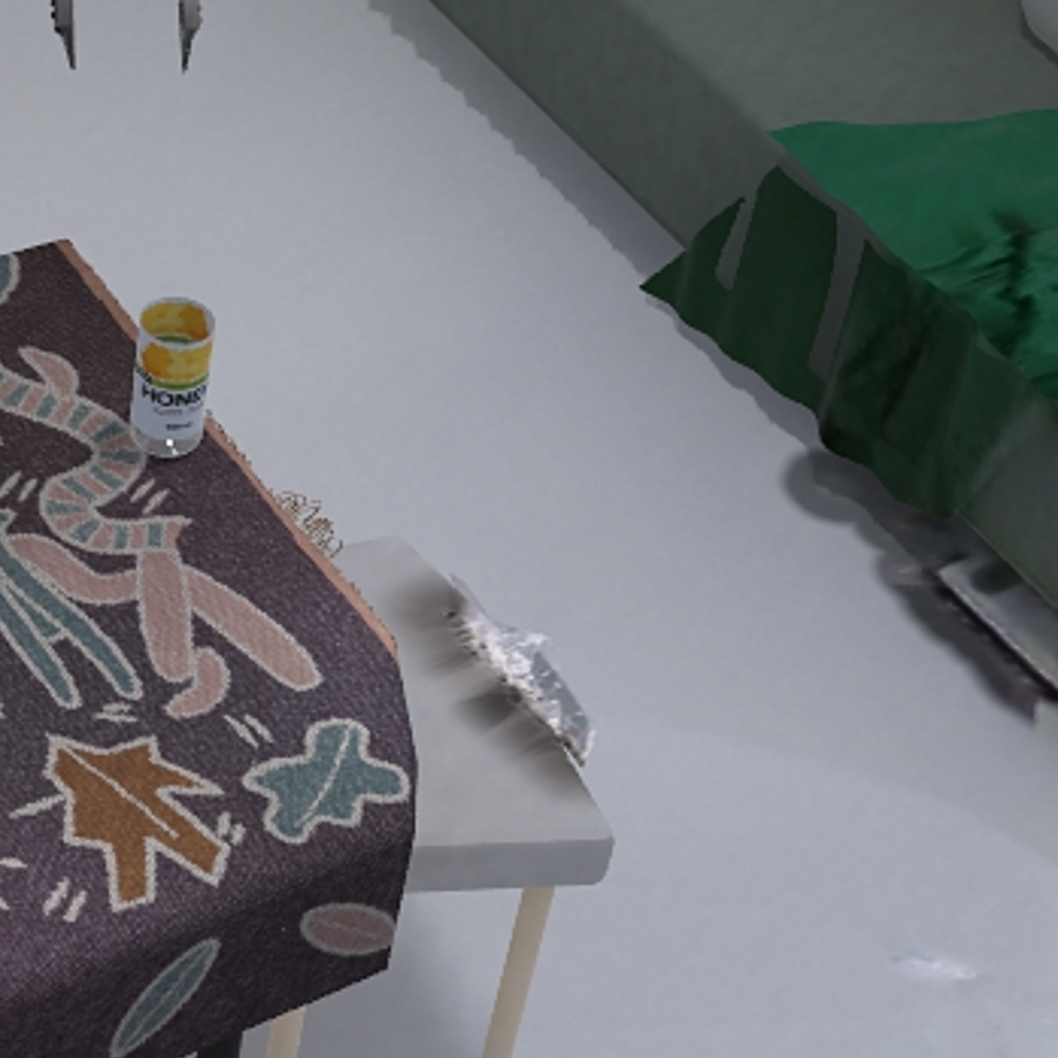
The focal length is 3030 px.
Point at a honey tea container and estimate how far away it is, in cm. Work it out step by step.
Pixel: (156, 425)
Edge pixels: (162, 457), (180, 297)
Span in pixels = √((180 − 162)² + (457 − 297)²) = 161 px
True span ≈ 12.9 cm
Depth = focal length × true span / span in pixels = 3030 × 12.9 / 161 = 242.8 cm
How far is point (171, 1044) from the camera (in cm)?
218.4
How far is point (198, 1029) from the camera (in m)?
2.19
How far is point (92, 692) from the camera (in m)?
2.23
